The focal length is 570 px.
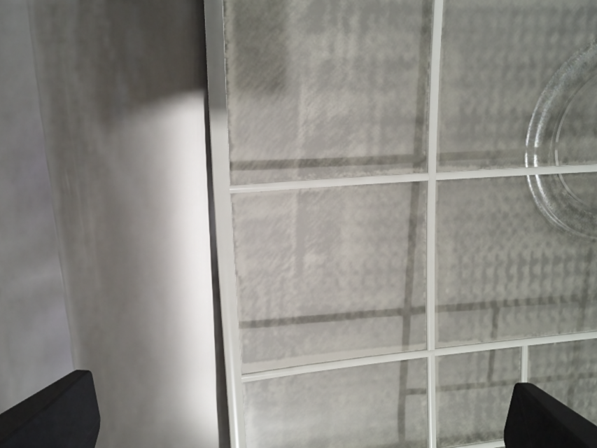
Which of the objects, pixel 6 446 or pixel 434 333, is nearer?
pixel 6 446

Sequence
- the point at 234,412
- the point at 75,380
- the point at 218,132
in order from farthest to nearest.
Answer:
1. the point at 234,412
2. the point at 218,132
3. the point at 75,380

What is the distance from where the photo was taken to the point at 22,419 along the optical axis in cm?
8.3

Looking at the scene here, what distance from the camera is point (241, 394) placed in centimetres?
25.6

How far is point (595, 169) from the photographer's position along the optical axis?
277 mm

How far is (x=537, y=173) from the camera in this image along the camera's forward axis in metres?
0.27

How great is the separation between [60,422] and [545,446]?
79 millimetres

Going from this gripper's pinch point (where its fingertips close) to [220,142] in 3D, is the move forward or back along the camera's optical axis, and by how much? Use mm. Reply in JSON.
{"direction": "forward", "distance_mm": 128}

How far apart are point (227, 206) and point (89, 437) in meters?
0.15

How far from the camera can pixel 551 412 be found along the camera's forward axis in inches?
3.56

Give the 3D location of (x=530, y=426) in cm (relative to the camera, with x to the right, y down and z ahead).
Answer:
(4.0, 3.5, 9.8)

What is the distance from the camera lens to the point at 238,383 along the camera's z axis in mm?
255

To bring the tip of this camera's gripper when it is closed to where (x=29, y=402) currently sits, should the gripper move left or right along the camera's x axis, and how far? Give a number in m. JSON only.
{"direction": "left", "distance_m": 0.043}

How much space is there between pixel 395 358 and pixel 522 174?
107 millimetres

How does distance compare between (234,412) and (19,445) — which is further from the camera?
(234,412)

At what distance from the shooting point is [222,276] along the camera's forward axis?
0.812 ft

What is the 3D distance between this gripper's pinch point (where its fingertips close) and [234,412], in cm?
15.9

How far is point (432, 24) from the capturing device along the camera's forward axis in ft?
0.81

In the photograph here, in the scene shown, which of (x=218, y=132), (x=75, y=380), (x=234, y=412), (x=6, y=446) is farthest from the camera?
(x=234, y=412)

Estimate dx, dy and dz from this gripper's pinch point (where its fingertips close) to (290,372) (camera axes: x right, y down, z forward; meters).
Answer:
(-0.004, 0.035, 0.153)

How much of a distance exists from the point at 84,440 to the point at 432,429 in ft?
0.70

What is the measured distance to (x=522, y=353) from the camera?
0.29 meters

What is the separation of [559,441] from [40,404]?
8.0 centimetres

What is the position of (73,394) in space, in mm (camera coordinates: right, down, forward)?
(-39, 30, 98)

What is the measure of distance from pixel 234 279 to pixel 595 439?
18.2 cm

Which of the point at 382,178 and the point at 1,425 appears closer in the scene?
the point at 1,425

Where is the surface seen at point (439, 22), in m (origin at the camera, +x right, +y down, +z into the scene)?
(0.061, -0.087, 0.245)
